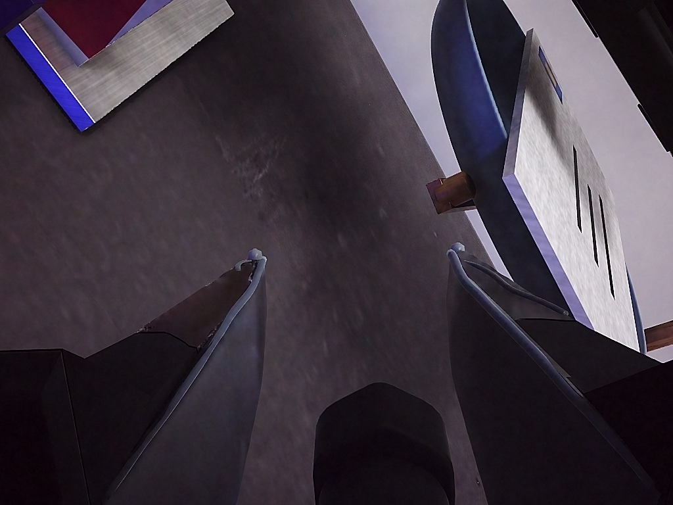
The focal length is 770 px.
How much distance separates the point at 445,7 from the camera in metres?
0.306

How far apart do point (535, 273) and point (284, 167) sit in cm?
19.4

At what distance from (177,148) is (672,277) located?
0.523m

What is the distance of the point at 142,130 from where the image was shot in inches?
13.02

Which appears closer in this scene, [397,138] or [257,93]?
[257,93]

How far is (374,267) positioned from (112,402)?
423 mm

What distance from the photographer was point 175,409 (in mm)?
81

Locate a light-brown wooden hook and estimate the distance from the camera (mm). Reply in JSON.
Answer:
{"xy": [444, 191], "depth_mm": 277}

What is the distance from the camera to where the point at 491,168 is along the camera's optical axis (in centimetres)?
27.2

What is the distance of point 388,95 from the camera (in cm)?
65.5

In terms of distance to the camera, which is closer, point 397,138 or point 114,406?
point 114,406

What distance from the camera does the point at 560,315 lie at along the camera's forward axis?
0.325 feet

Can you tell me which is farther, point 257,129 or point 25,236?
point 257,129

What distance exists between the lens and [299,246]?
412mm

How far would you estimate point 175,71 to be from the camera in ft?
1.224

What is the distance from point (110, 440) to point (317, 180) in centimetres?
40.4

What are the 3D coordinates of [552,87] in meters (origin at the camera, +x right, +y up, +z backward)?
(0.110, 0.084, -0.390)

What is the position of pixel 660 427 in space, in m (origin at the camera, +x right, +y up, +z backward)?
(0.026, -0.014, -0.061)

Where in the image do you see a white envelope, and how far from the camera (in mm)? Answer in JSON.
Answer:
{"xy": [572, 246], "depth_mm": 267}
